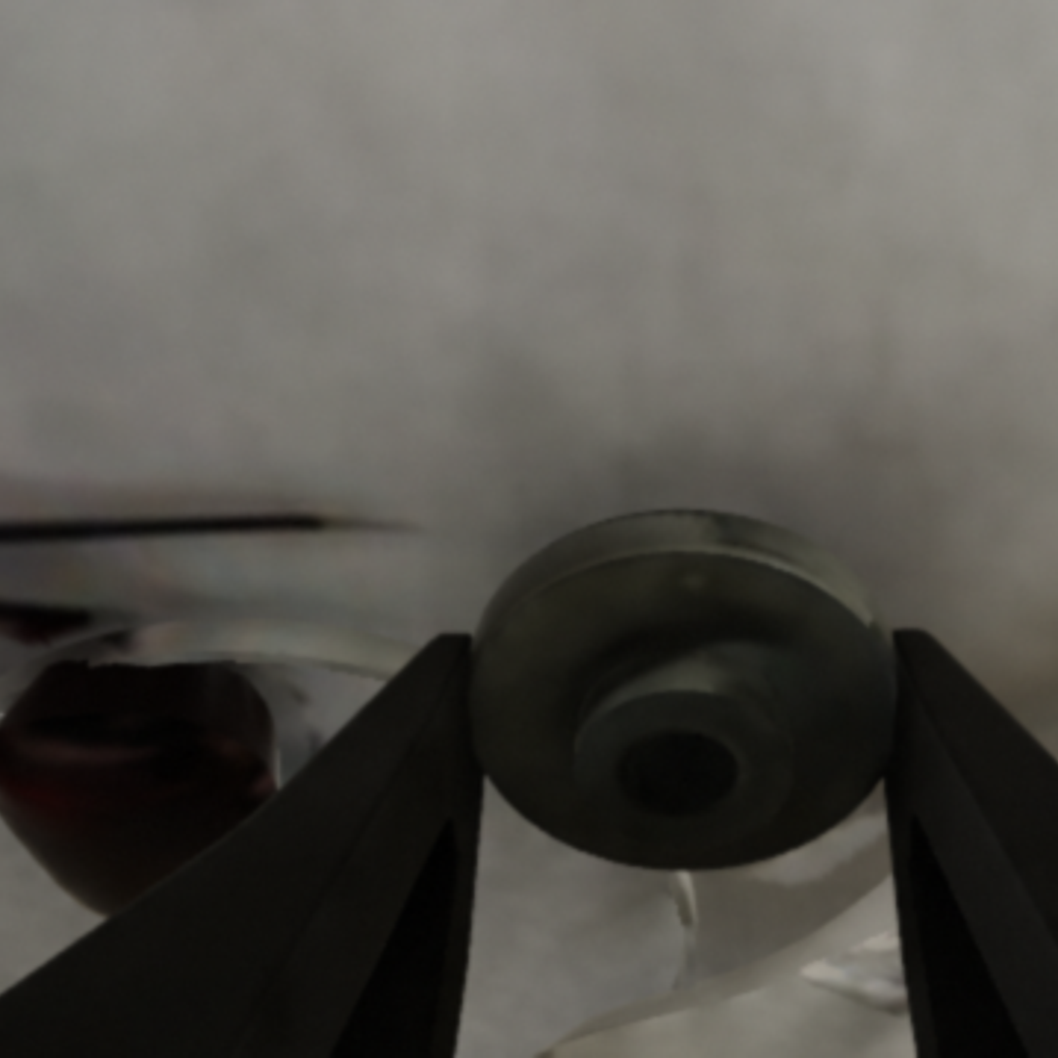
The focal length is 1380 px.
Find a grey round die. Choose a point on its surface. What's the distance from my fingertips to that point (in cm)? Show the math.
Where the fingertips would meet: pixel (682, 686), depth ≈ 11.7 cm
Grey round die: pixel (711, 747), depth ≈ 11.4 cm
Ahead = object depth - fingertip depth = 11.4 - 11.7 = -0.3 cm
Right of the fingertips ≈ 0.2 cm
Down from the fingertips ≈ 0.4 cm
Distance = √(ahead² + right² + down²) = √((-0.3)² + 0.2² + 0.4²) = 0.5 cm
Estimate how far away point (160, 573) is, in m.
0.138
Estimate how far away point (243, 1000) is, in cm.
6.3
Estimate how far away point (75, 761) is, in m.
0.127
